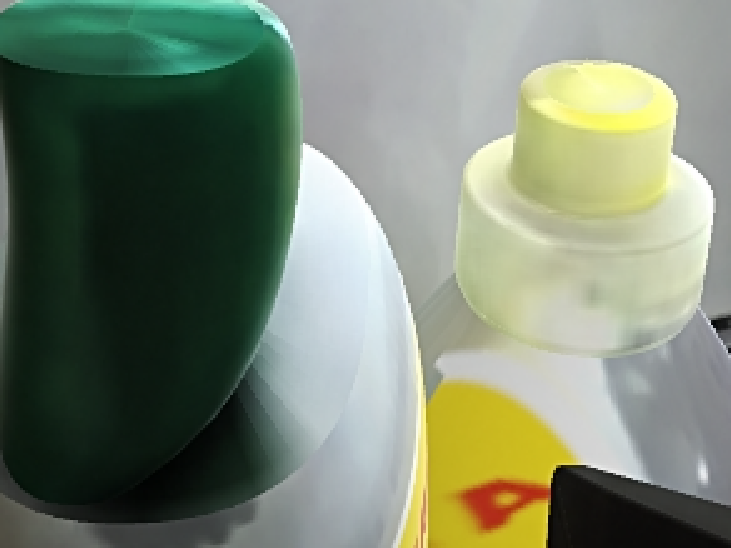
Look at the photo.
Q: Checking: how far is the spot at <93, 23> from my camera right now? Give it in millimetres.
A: 116
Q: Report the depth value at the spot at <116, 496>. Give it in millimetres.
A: 112
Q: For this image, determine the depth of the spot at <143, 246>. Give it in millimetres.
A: 109
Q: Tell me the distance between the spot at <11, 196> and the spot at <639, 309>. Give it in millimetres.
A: 65
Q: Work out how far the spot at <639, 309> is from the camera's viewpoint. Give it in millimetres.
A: 149
